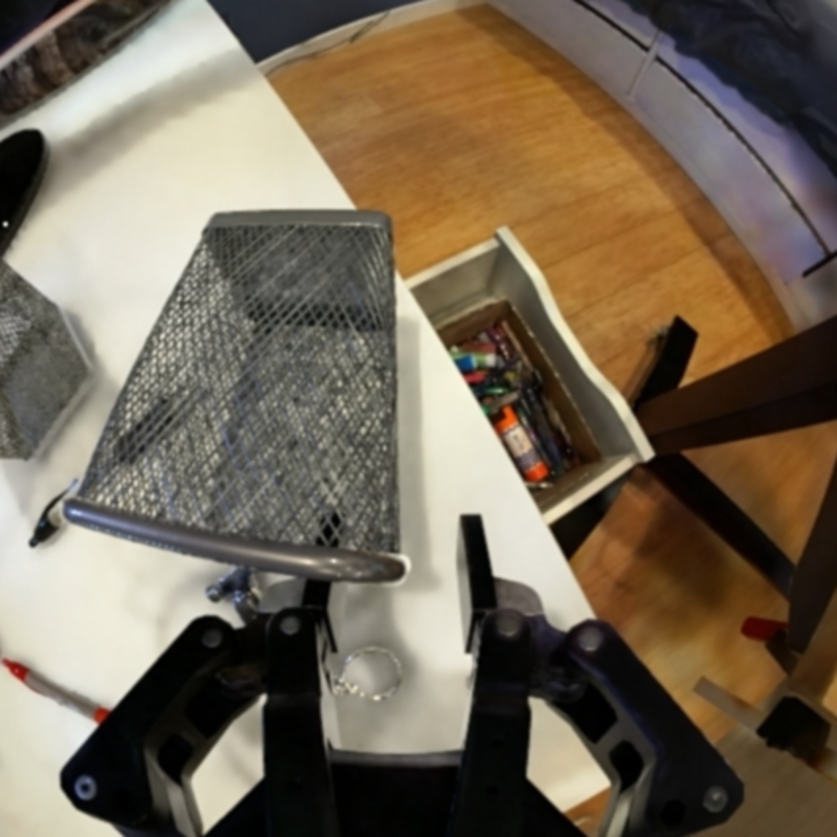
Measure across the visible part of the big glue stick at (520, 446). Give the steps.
True size: about 8.2 cm
Edges: (505, 420), (540, 478)
Apparent size = sqrt((540 - 505)^2 + (478 - 420)^2) = 68 px
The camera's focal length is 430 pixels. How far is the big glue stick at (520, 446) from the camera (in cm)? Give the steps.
Distance = focal length * true size / apparent size = 430 * 8.2 / 68 = 51.9 cm
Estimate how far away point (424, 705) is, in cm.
16.4
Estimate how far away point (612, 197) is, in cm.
102.1
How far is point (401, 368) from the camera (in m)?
0.187
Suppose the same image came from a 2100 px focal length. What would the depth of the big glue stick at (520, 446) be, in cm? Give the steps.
Distance = focal length * true size / apparent size = 2100 * 8.2 / 68 = 253.2 cm
